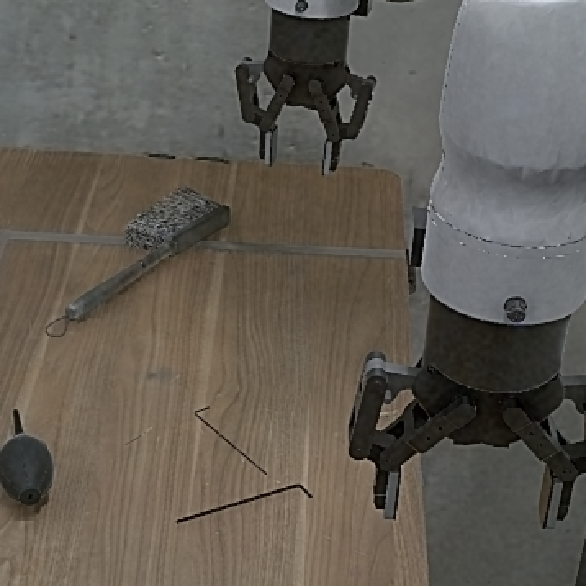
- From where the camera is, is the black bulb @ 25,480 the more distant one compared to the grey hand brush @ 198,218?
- no
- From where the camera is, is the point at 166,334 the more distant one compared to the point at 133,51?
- no
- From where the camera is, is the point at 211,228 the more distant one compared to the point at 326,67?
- yes
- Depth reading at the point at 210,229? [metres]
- roughly 1.77 m
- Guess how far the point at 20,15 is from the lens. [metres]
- roughly 1.86 m
